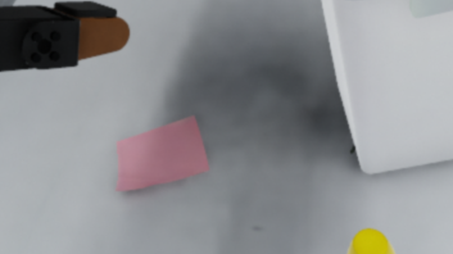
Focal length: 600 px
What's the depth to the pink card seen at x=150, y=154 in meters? 0.442 metres.
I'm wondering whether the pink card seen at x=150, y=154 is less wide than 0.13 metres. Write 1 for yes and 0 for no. 1
